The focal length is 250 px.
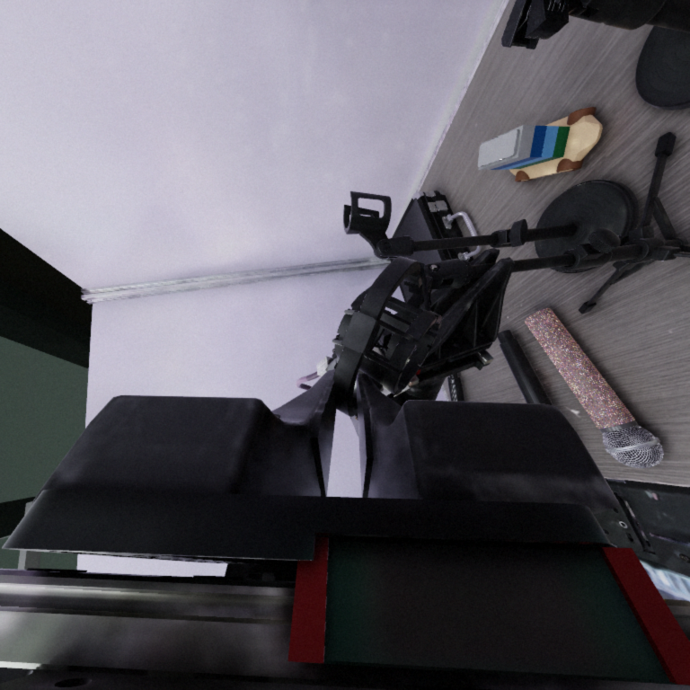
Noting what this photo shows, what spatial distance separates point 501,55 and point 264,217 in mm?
546

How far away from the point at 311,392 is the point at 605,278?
44.3 centimetres

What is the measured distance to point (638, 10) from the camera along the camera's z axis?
0.608ft

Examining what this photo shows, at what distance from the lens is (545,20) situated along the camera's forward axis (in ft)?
0.558

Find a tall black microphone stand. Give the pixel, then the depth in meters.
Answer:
(606, 206), 0.306 meters

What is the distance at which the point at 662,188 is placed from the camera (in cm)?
27.5

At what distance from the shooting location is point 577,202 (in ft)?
1.092

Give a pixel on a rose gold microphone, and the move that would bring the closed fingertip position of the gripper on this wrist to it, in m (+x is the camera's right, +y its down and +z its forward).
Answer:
[542, 324], offset (0.304, -0.045, 0.249)

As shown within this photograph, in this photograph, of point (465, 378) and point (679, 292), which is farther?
point (465, 378)

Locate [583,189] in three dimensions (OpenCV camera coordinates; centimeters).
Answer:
(30.7, -20.1, 32.5)

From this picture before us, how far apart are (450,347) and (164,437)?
24.3cm

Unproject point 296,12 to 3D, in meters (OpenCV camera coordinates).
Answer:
(-0.069, -0.480, 0.364)

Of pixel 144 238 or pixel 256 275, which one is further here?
pixel 256 275

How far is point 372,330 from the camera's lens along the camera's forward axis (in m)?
0.108

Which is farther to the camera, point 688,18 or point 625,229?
point 625,229

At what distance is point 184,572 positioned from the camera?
559 millimetres

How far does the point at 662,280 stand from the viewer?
0.945 ft

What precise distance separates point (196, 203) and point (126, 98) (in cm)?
19.3

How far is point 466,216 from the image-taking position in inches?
20.62
